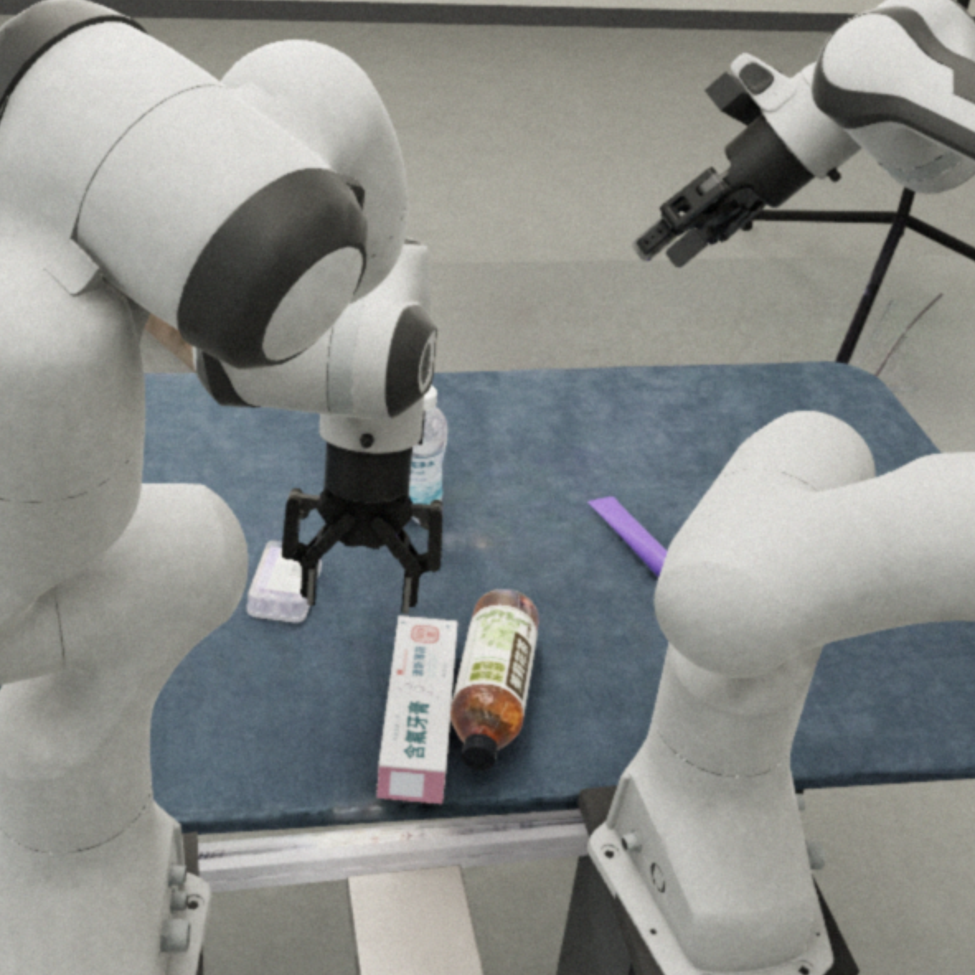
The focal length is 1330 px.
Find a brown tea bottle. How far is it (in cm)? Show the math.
Pixel: (475, 706)
Opposite edges: (462, 661), (531, 673)
Size in pixels = √((531 - 462)² + (673 - 661)²) = 70 px
Real size ≈ 6.5 cm
Distance from the camera = focal length · real size / size in pixels = 1330 · 6.5 / 70 = 123.5 cm
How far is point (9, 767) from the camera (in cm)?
87.5
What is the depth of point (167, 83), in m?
0.614
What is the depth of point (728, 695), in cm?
97.8
